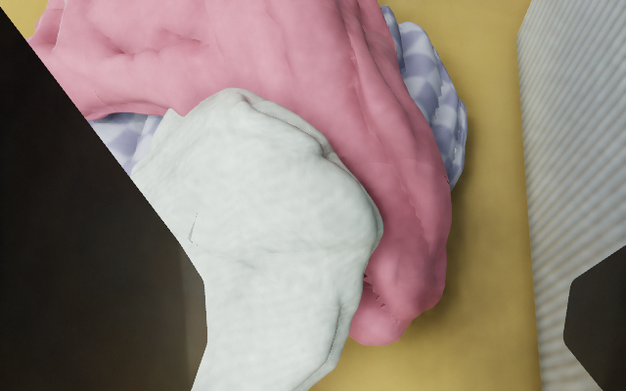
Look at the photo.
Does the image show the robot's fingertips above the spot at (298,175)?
No.
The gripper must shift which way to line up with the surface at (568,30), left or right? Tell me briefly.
From what I can see, right.
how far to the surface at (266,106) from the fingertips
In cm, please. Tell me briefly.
Around 14.5 cm to the surface at (266,106).
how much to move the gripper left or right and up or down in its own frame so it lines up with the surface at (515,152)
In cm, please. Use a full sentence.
It's 10.6 cm to the right and 2.1 cm down in the gripper's frame.
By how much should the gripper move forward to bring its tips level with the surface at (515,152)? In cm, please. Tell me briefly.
The surface at (515,152) is 22.7 cm ahead.
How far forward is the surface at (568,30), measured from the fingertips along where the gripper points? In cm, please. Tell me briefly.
18.3 cm ahead.
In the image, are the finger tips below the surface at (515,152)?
Yes.
